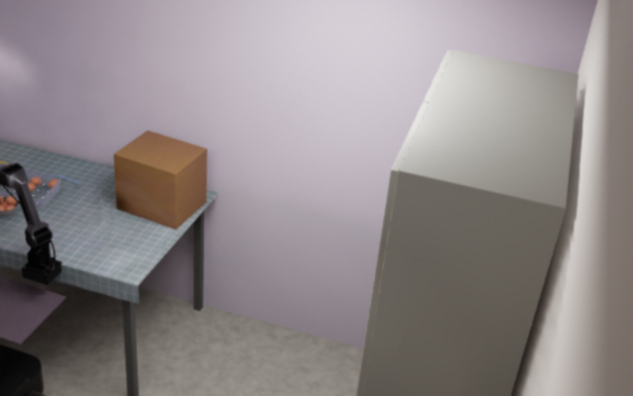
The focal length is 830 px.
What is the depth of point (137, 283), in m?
3.472
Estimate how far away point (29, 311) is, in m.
3.486
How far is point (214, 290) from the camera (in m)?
4.454
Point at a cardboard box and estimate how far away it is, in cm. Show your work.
Pixel: (156, 177)
Opposite edges: (113, 164), (206, 193)
Apparent size = √((206 - 113)² + (193 - 164)²) = 97 px
True size ≈ 45.7 cm
Depth = focal length · true size / apparent size = 830 · 45.7 / 97 = 391.0 cm
